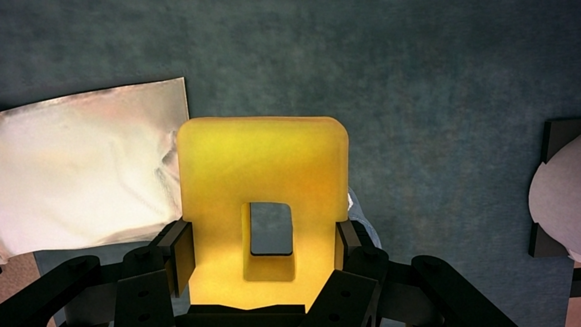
Along the viewing direction, how far away is point (381, 146)? Say it as you would aloud. Thirty-six centimetres
Please tell me the depth of point (59, 190) as seen from the camera. Say it as you would aloud. Thirty-two centimetres
distance camera point (562, 73)
Say it as you would aloud. Thirty-four centimetres
Of point (375, 48) and point (435, 277), which lies nearer to the camera? Point (435, 277)
i need the depth for point (446, 187)
Say it as you would aloud. Thirty-seven centimetres
Need depth of point (425, 103) from the camera. Say it as you would aloud. Thirty-five centimetres
Estimate the real-world distance between point (425, 103) and point (375, 48). Say it as you would aloud. Nine centimetres
